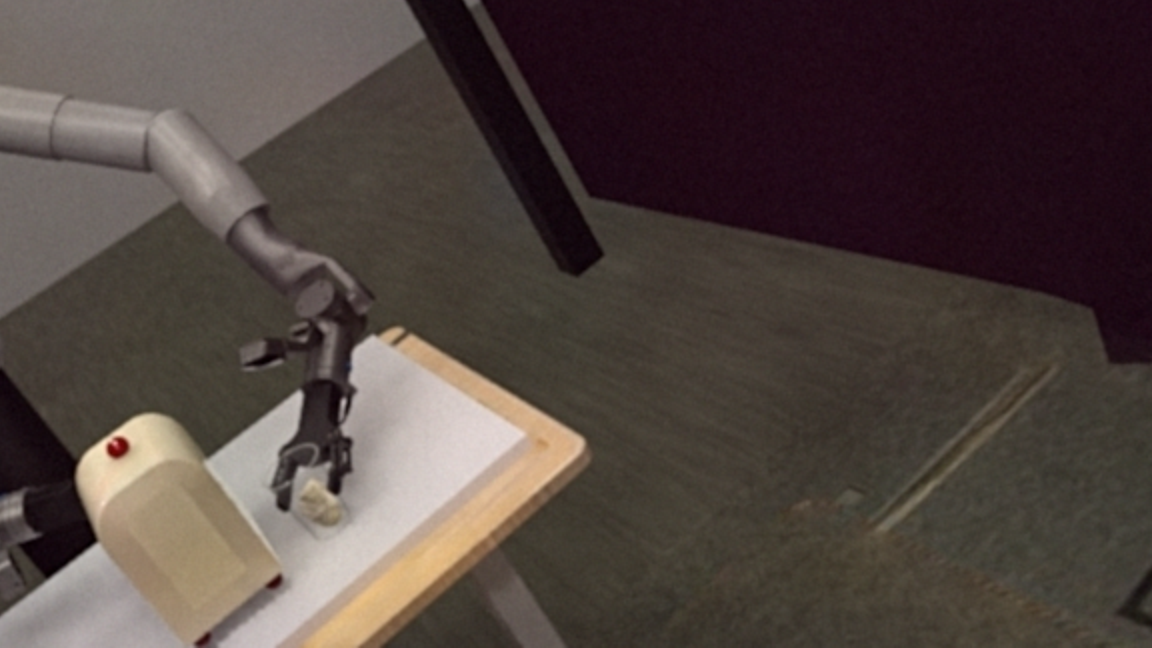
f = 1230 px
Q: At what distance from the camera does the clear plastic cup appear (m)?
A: 1.37
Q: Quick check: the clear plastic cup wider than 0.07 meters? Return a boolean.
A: false
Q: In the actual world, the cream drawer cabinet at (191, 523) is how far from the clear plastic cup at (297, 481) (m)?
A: 0.12
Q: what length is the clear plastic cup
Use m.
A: 0.11
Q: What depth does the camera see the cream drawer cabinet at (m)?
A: 1.30
